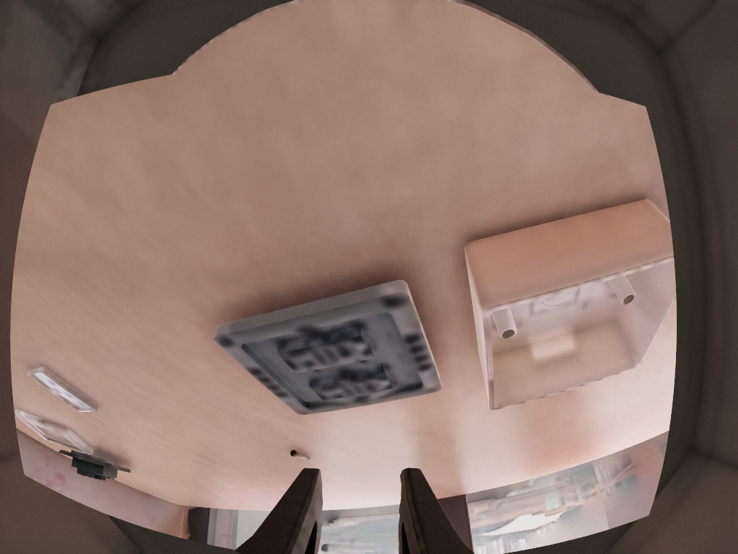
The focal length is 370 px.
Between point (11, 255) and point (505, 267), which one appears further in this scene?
point (505, 267)

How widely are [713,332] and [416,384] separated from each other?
0.18m

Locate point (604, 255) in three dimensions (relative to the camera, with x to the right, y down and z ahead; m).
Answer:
(0.079, -0.007, 0.107)

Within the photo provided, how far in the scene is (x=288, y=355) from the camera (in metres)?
0.15

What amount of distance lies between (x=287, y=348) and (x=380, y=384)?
5.0 centimetres

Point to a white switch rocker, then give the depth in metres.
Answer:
[55,384], 0.214 metres

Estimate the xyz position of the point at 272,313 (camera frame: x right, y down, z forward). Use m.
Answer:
(-0.038, 0.014, 0.141)

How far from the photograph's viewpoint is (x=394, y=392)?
18.3cm

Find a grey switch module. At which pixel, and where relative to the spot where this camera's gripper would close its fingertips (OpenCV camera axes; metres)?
(340, 356), offset (-0.010, -0.025, 0.057)

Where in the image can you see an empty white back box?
(563, 296)

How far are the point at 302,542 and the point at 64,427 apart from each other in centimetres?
41.6

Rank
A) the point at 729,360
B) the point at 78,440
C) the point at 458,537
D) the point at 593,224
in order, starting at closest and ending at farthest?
the point at 729,360 < the point at 458,537 < the point at 593,224 < the point at 78,440

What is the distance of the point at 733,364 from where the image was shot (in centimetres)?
1.1

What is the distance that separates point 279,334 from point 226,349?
0.092 ft

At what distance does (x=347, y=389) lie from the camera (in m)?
0.17

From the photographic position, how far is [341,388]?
173 millimetres

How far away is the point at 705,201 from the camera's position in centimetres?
1.3

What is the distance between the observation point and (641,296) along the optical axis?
0.14m

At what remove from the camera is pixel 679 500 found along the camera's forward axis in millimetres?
11

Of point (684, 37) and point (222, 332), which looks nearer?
point (684, 37)
